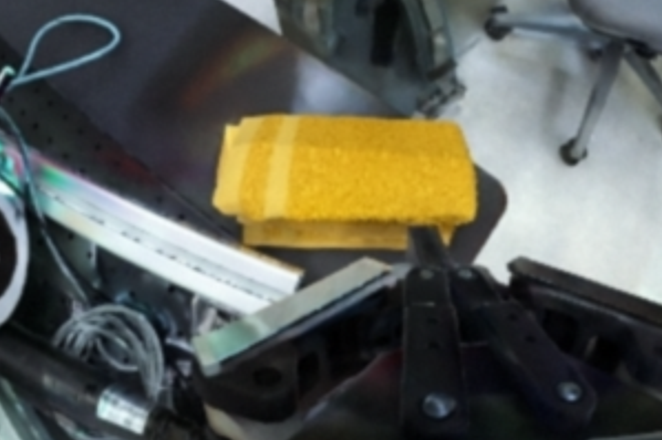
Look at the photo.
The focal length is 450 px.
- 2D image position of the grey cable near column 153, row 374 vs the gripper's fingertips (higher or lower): Lower.
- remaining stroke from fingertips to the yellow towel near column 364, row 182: 4.6 in.
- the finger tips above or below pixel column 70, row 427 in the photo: Above.
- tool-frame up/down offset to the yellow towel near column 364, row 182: Down by 0.5 in.
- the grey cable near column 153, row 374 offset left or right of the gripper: Left by 6.7 in.
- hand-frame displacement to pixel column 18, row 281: Left by 10.8 in, down by 3.0 in, forward by 2.9 in.
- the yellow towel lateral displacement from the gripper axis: Left by 0.7 in.
